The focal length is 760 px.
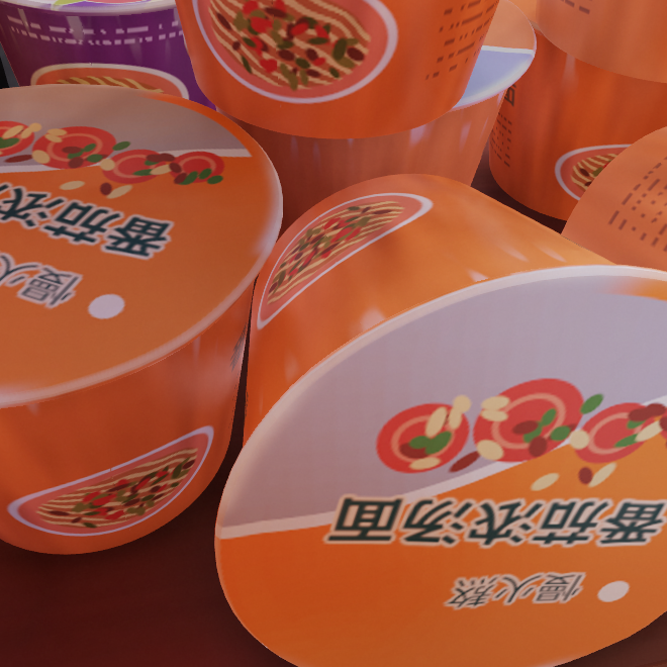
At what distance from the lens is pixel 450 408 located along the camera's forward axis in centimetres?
16.0

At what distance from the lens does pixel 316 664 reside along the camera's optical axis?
8.23 inches

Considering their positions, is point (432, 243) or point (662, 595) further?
point (662, 595)

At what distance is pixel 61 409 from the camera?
17.7 centimetres

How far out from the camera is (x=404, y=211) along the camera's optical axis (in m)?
0.202

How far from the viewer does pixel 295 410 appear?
0.157m

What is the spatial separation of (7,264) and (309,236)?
8.1cm

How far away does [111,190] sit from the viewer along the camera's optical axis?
0.212 metres

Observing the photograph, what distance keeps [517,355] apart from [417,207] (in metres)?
0.064

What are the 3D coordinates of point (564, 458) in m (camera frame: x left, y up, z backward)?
(-0.052, -0.028, -0.172)

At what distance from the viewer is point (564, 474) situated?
0.175m

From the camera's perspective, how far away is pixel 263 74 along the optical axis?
216 millimetres

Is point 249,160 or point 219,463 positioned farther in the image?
point 219,463

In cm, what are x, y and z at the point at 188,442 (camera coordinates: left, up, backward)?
(4.1, -3.1, -22.4)

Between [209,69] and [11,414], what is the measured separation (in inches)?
4.68

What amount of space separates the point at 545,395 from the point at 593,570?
6.4cm

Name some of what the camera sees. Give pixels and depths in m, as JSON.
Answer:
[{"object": "orange noodle cup", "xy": [523, 441], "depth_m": 0.168}]

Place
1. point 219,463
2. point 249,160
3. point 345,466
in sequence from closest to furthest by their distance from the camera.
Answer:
point 345,466 → point 249,160 → point 219,463
